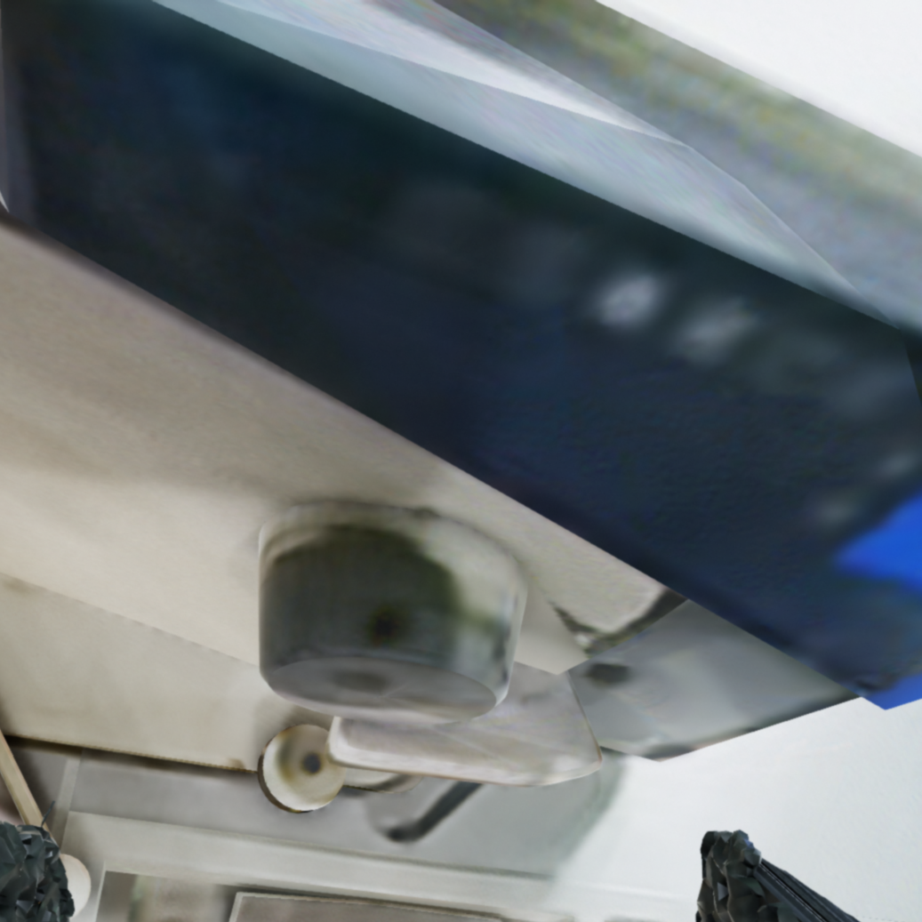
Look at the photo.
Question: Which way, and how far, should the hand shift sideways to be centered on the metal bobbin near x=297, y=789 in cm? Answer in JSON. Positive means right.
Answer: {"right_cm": -2.6}

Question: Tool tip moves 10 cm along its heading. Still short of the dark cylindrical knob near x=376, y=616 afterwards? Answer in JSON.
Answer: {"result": false}

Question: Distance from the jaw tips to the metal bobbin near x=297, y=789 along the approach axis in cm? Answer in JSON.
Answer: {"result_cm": 13.5}

